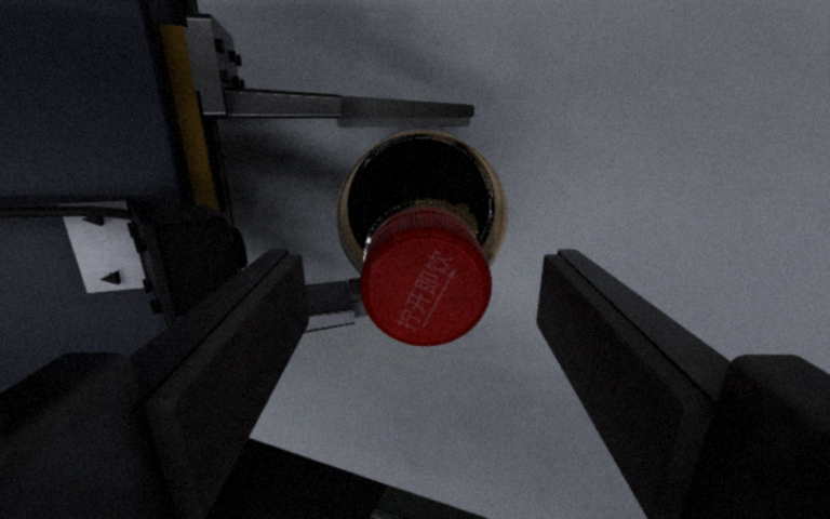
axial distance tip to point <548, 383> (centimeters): 16
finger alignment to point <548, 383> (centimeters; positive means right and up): [10, -15]
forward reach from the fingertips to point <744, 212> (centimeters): 16
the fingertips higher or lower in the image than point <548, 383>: higher
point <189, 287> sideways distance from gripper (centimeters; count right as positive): -6
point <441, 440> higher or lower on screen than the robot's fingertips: lower
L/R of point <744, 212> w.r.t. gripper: right
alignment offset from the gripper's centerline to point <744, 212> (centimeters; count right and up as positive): [20, -2]
